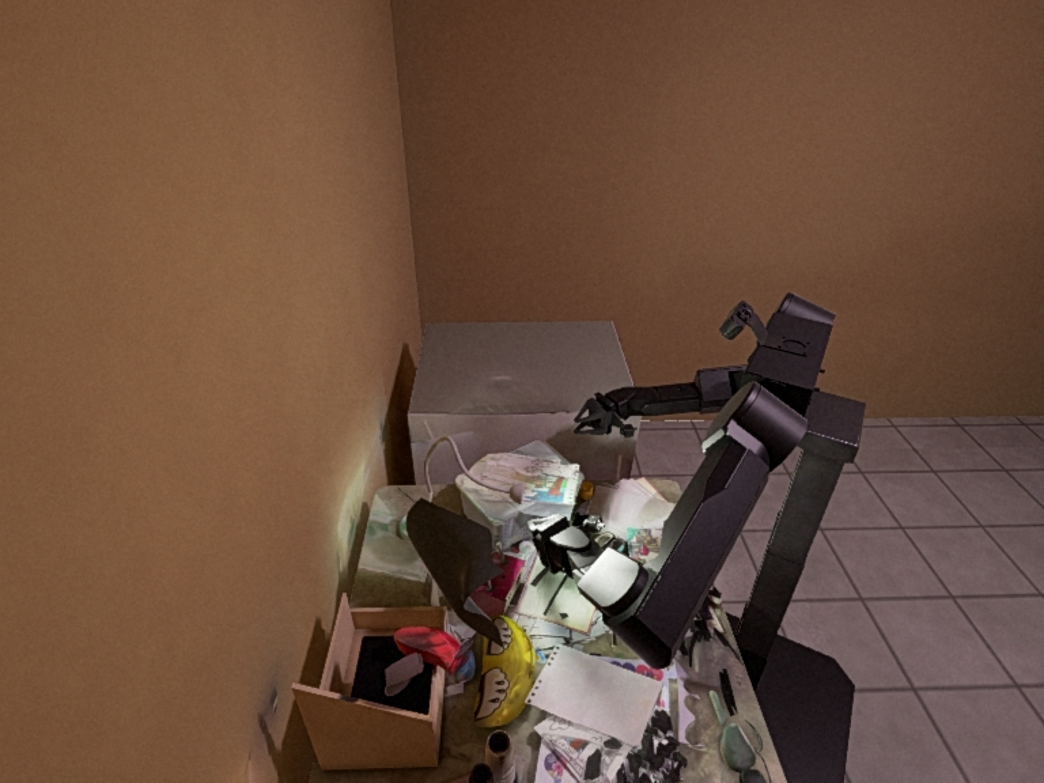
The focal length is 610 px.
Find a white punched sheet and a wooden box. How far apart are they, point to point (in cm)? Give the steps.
White punched sheet: at (596, 685), depth ≈ 111.4 cm
Wooden box: at (350, 742), depth ≈ 97.5 cm
Gap in the image plane ≈ 40.9 cm
Depth gap = 111.4 - 97.5 = 13.9 cm
Straight-line distance = √(gap in the image plane² + depth gap²) = √(40.9² + 13.9²) = 43.2 cm
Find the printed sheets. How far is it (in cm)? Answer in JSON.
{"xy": [571, 748], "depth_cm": 102.6}
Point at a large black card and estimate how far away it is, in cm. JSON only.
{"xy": [445, 544], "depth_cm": 115.3}
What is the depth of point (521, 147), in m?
2.38
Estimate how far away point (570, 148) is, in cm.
239.0
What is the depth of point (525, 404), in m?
1.80
